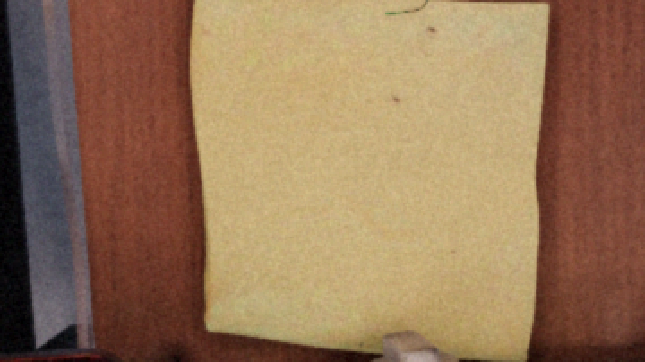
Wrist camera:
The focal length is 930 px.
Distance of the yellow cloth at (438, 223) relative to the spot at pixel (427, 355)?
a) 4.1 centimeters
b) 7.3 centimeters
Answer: a
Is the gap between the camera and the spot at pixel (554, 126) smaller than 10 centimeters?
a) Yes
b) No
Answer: b
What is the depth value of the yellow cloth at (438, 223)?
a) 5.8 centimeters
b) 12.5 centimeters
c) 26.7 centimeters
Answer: c
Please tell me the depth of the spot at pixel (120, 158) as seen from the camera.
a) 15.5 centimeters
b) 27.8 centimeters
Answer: b
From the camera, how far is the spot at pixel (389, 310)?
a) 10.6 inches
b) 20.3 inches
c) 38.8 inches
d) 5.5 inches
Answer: a
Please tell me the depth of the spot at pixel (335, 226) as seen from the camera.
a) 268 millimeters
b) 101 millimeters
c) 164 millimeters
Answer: a
